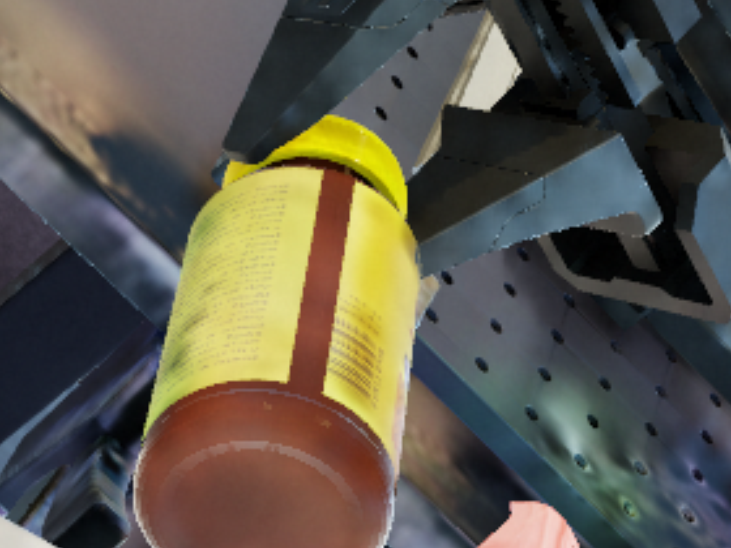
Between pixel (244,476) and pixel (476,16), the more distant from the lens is pixel (476,16).
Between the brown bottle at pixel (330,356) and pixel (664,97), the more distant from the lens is pixel (664,97).
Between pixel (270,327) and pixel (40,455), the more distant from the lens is pixel (40,455).
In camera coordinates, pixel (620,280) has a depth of 26.2 inches.
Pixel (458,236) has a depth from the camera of 23.6 inches.
